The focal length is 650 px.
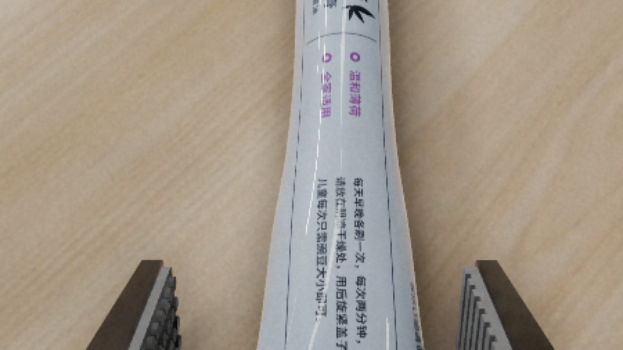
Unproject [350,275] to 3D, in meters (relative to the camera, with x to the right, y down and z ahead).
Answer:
(0.008, 0.021, 0.140)

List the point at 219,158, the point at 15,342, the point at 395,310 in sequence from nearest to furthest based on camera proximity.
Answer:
the point at 395,310 < the point at 15,342 < the point at 219,158

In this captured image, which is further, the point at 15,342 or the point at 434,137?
the point at 434,137

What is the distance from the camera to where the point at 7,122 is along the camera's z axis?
19.0 centimetres

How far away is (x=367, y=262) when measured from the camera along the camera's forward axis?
141 mm

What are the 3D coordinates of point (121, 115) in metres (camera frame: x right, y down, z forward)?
(-0.056, -0.018, 0.191)

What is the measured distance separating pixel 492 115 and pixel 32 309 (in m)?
0.135

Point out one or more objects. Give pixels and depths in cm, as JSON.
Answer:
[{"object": "white toothpaste tube", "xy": [328, 306], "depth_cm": 13.7}]

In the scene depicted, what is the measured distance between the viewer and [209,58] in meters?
0.200

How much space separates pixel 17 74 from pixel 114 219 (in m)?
0.061

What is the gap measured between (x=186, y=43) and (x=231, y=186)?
53 millimetres

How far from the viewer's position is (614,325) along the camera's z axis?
162mm

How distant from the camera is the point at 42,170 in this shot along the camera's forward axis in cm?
18.3

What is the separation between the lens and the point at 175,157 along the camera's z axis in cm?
18.4

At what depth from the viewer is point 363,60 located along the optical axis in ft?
0.539

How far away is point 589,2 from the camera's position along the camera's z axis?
0.210 metres

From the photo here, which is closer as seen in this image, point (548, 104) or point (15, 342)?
point (15, 342)

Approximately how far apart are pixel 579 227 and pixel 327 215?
7.3cm
